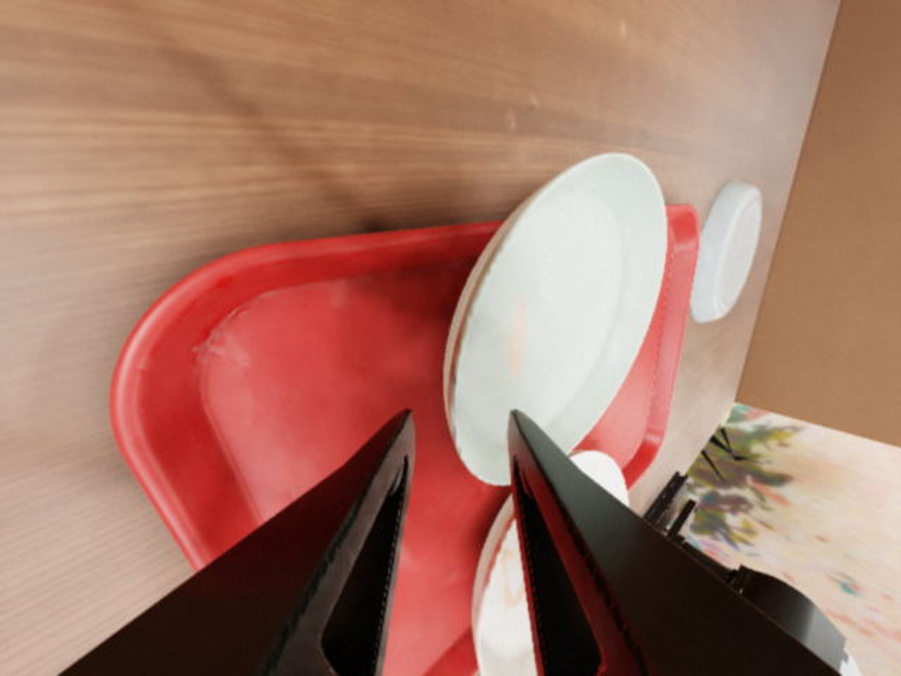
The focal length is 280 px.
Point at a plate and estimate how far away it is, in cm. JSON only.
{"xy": [720, 242], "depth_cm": 31.4}
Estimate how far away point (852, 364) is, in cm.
56.4
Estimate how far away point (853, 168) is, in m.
0.496
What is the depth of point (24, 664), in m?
0.082
